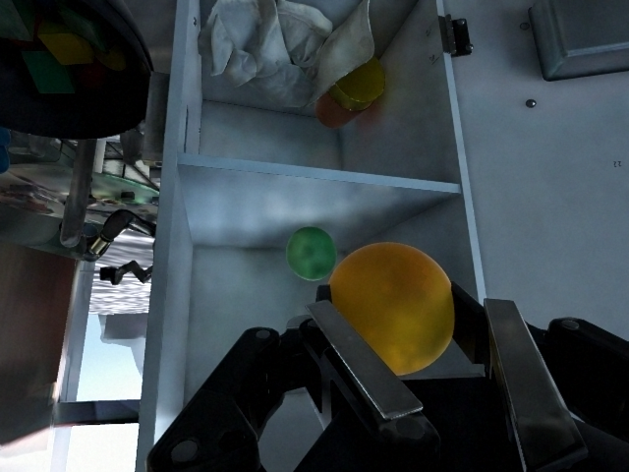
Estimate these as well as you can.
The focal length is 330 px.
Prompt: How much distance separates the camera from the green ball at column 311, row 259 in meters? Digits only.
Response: 0.364

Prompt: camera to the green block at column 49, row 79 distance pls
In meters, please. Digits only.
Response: 0.291

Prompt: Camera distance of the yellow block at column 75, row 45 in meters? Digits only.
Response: 0.271

